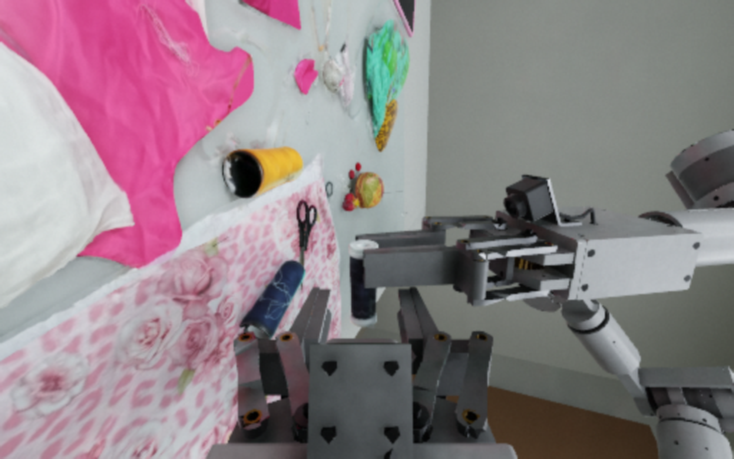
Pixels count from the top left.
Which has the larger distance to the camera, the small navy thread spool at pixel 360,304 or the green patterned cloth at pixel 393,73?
The green patterned cloth.
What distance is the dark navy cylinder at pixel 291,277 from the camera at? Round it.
Around 41 centimeters.
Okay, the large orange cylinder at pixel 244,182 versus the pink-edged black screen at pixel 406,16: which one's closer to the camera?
The large orange cylinder.
